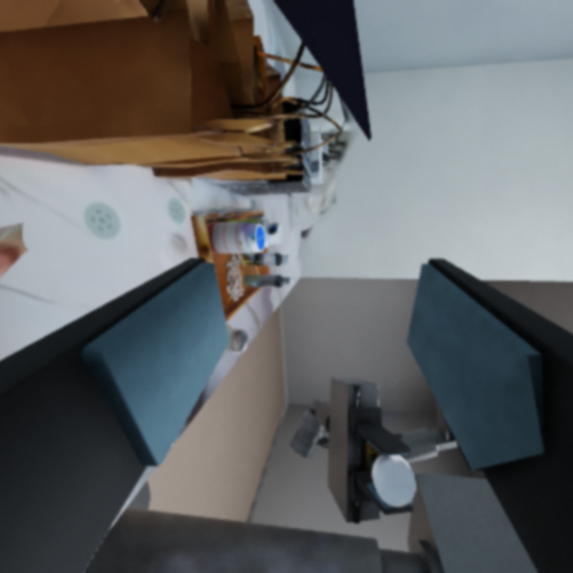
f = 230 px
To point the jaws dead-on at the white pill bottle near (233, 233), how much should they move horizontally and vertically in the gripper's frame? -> Left by 14.1 centimetres; down by 4.6 centimetres.
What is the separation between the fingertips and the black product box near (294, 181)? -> Approx. 38.5 centimetres.
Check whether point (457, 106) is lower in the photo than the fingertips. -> No.
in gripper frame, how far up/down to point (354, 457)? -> Down by 28.0 centimetres.
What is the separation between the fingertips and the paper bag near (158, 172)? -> Approx. 33.3 centimetres.
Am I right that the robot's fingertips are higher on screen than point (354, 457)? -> Yes.
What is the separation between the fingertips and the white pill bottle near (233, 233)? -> Approx. 34.7 centimetres.
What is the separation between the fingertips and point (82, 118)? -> Approx. 18.1 centimetres.
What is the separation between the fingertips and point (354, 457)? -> Approx. 30.4 centimetres.
